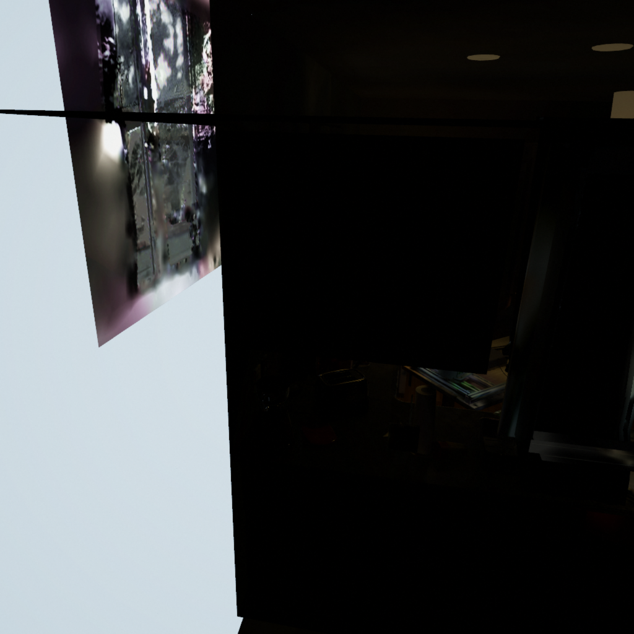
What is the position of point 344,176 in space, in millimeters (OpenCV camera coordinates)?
(88, -449, 1552)

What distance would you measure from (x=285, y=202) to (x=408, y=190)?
402mm

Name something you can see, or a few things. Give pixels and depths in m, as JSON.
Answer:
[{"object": "toaster", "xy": [330, 399], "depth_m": 2.246}, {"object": "blender jug", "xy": [272, 386], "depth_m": 2.008}, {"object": "paper towel roll", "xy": [421, 404], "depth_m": 2.006}]

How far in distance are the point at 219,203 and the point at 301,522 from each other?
142.1 centimetres

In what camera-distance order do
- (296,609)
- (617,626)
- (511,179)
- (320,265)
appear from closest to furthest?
1. (511,179)
2. (320,265)
3. (617,626)
4. (296,609)

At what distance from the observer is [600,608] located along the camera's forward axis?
2.004m

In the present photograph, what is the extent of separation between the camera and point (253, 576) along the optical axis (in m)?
2.337

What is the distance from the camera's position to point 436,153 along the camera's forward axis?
147.9 centimetres

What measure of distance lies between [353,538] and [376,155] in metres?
1.601

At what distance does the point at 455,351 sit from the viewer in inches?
66.23

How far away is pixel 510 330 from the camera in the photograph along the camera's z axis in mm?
3339

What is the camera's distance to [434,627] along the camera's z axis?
221.9 cm

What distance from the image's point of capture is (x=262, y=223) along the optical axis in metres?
1.656

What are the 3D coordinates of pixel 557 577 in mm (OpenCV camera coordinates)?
(985, 1069, 1995)

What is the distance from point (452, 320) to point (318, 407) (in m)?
0.906

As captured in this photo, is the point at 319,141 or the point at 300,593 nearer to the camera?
the point at 319,141

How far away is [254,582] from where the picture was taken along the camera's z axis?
7.714 feet

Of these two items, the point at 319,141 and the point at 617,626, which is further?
the point at 617,626
